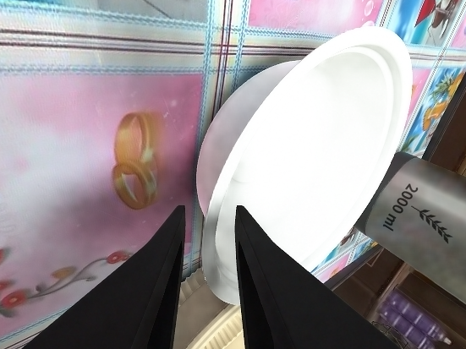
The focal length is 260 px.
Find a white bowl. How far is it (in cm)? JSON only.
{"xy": [342, 143], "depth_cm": 19.0}
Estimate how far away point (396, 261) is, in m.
1.13
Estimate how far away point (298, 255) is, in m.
0.18
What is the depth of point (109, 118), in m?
0.11
